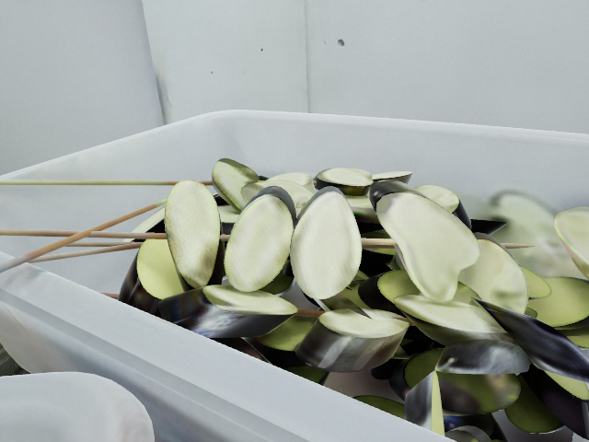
In camera coordinates, the spot at (141, 45) has a depth of 1297 mm.
Between the spot at (303, 433) and the spot at (336, 376), the one more in the foreground is the spot at (303, 433).
The z-distance from the camera to the spot at (424, 244) is 202 mm.
The actual distance between the spot at (132, 132) and the spot at (336, 376) is close to 1318 mm.
Checking the spot at (132, 132) against the spot at (253, 306), the one with less depth is the spot at (253, 306).
The range from the camera to the spot at (68, 239) is 177 mm.
